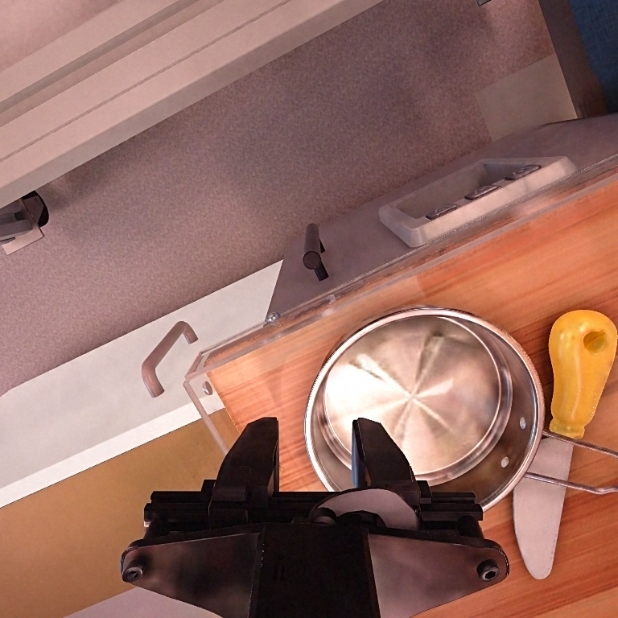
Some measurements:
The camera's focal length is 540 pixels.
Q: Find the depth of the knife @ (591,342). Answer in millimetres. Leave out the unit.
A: 229
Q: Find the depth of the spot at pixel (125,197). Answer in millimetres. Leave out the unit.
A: 732
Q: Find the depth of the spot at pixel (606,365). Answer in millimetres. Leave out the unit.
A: 224
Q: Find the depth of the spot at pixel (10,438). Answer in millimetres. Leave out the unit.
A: 474
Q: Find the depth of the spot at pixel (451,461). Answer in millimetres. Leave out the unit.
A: 254
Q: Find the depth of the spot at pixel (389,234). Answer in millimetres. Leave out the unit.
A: 433
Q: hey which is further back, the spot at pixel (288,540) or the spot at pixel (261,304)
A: spot at pixel (261,304)
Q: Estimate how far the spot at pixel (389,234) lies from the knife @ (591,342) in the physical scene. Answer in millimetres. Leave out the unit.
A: 224
